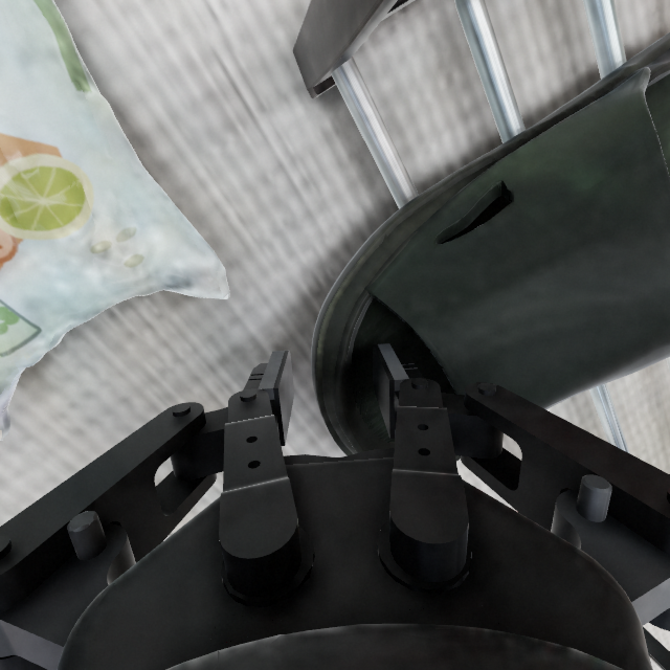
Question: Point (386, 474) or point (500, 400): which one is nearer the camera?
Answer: point (386, 474)

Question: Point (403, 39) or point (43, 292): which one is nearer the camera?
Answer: point (43, 292)

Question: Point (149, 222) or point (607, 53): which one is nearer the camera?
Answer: point (149, 222)

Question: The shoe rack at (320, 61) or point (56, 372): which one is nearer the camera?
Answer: the shoe rack at (320, 61)

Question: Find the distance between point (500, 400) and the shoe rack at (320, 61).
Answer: around 0.129 metres

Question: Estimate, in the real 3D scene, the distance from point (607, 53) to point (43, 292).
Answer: around 0.245 metres

